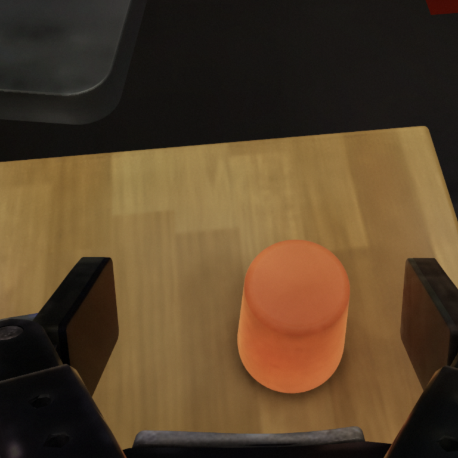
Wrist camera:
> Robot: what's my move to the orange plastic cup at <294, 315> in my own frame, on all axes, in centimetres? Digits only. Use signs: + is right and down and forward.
[+1.0, +2.0, +2.3]
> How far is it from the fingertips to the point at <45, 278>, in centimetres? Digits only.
12.8
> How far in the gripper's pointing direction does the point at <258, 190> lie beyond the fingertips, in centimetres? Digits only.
11.9
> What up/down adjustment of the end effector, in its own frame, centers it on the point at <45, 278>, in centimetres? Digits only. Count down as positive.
+3.5
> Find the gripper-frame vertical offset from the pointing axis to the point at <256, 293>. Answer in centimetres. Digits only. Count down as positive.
+1.5
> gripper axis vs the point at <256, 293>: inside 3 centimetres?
yes
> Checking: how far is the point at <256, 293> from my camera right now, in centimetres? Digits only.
18.6
